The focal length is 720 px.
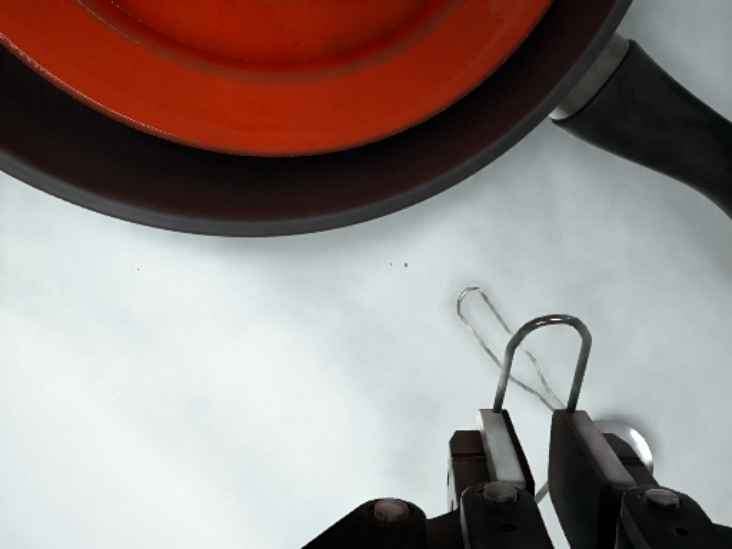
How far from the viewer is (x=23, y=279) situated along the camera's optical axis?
0.302 meters

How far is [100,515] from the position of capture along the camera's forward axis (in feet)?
1.097

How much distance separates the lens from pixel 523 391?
370 mm

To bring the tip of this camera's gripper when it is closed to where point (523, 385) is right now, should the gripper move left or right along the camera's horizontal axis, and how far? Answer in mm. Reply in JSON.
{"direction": "right", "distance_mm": 44}

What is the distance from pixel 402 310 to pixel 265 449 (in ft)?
0.305

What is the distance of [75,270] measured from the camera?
0.306 metres

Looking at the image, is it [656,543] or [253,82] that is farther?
[253,82]

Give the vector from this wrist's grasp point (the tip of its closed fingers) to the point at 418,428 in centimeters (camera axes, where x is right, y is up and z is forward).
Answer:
(-1.0, -3.7, 19.7)

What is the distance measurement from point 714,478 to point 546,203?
19.8 centimetres

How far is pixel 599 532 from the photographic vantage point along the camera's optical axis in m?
0.127

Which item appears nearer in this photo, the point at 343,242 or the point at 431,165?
the point at 431,165

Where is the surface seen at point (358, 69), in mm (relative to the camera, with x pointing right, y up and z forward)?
(-3, 79, 278)

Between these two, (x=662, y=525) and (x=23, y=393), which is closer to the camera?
(x=662, y=525)

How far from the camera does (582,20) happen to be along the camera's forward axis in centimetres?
28.0

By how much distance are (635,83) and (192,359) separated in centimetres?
21.9

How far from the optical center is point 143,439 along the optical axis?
0.331 metres

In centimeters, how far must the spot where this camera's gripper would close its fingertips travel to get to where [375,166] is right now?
15.3

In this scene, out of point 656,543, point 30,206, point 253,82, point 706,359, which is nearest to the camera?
point 656,543

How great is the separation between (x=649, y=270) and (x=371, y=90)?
0.183 meters

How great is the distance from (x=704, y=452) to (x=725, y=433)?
0.053 feet

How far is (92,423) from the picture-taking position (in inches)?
12.73

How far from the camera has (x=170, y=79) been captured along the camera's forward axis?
0.261 m

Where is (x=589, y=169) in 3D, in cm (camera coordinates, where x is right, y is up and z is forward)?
(10.8, 5.1, 34.9)

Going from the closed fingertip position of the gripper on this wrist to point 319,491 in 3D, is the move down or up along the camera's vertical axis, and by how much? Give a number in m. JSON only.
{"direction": "down", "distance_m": 0.067}

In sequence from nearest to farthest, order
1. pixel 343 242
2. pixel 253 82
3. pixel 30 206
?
pixel 253 82 < pixel 30 206 < pixel 343 242

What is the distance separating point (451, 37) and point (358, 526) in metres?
0.218

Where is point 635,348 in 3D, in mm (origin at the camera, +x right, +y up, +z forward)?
(141, -39, 380)
